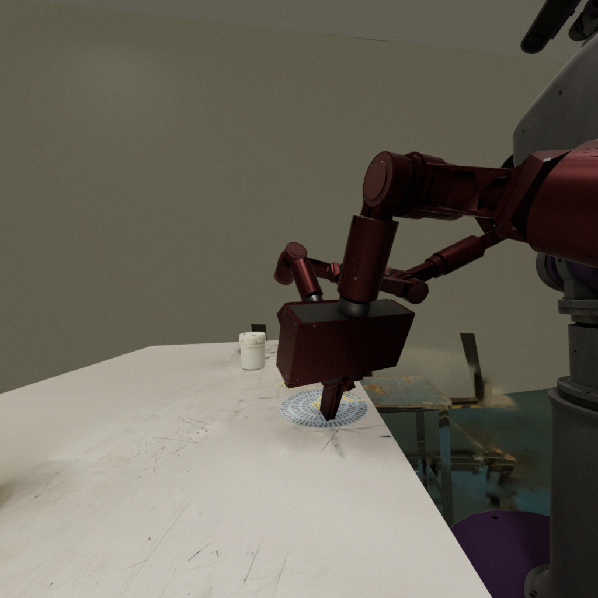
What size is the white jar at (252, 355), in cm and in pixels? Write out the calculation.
Actual span ≈ 6.6 cm
Endpoints: (252, 344), (253, 370)
Span in the image = √((253 − 252)² + (370 − 344)²) = 26 px
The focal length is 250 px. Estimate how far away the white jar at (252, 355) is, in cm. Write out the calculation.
Distance from the camera = focal length × actual span ÷ span in the image = 250 × 6.6 ÷ 26 = 63.5 cm
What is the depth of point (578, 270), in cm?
41.4
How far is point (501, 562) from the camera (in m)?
0.571
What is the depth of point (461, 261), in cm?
73.3
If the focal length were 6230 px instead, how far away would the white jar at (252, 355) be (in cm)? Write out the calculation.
Distance from the camera = focal length × actual span ÷ span in the image = 6230 × 6.6 ÷ 26 = 1581.5 cm
